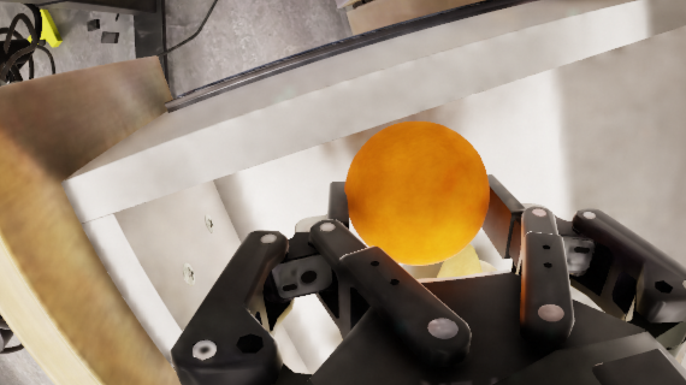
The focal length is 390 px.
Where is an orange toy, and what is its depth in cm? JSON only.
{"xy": [442, 177], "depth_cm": 13.1}
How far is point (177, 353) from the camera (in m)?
0.069
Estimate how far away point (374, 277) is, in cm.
9.0
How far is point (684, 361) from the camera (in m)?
0.091
